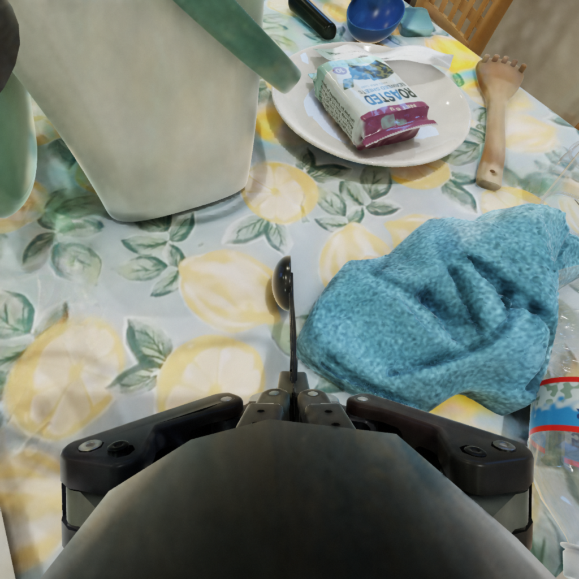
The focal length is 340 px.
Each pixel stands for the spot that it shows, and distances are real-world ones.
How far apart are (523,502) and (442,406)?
0.550 feet

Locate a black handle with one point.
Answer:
(328, 30)

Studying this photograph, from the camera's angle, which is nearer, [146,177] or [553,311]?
[553,311]

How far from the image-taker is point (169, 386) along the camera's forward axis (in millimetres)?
236

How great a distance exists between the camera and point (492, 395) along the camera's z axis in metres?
0.231

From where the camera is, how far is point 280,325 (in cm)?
26.4

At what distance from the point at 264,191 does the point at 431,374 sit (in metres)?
0.220

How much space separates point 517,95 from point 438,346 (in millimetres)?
428

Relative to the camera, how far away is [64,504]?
0.300 ft

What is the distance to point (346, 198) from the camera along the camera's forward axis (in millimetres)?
333

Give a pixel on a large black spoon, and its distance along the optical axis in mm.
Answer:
[286,301], 239 mm

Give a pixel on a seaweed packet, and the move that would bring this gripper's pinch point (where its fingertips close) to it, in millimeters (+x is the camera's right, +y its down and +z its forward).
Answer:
(388, 107), offset (96, -233, 155)

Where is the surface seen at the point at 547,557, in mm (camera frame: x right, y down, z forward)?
(155, 162, 204)

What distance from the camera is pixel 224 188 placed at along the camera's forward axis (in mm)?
301

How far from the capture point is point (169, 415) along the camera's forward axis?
112mm

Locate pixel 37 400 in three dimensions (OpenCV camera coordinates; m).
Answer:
(-0.167, 0.074, 0.224)

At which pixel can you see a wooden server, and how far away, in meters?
(491,166), 0.357 meters

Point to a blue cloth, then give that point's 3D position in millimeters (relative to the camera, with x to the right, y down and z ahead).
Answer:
(467, 314), at (118, 17, 224)

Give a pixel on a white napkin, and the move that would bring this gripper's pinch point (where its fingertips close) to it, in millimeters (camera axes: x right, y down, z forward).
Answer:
(406, 51), offset (139, -340, 229)

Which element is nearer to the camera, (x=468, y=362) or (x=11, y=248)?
(x=468, y=362)

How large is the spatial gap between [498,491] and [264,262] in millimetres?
232

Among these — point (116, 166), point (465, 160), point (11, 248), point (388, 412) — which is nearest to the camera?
point (388, 412)

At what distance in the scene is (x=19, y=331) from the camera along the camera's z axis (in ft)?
0.806
